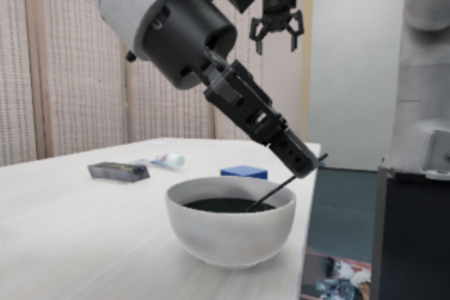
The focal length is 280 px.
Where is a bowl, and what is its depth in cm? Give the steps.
Location: (232, 238)
Endpoints: (169, 222), (293, 222)
Span in the image = 293 - 169 = 124 px
Actual span ~ 10.1 cm
Distance = focal length * actual span / span in the image = 280 * 10.1 / 124 = 22.8 cm
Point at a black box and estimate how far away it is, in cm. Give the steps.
Location: (98, 170)
Endpoints: (88, 168), (149, 175)
Span in the image = sqrt((149 - 88)**2 + (175 - 168)**2) = 61 px
Actual span ~ 12.3 cm
Distance = focal length * actual span / span in the image = 280 * 12.3 / 61 = 56.5 cm
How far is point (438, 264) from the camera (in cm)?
53.9
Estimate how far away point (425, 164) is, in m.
0.526
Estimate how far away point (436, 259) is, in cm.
54.0
